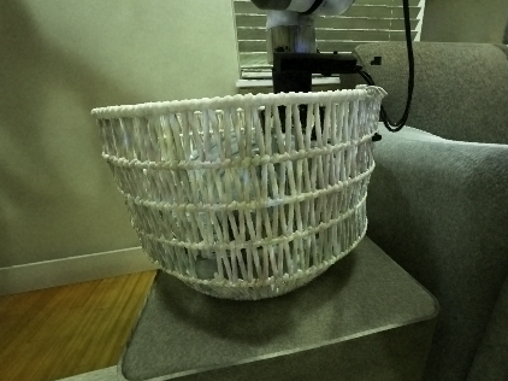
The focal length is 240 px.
[INFO] the white woven basket seen at (129, 171) camera depth: 32.4cm
[INFO] the white woven basket seen at (129, 171) real width: 37.4cm
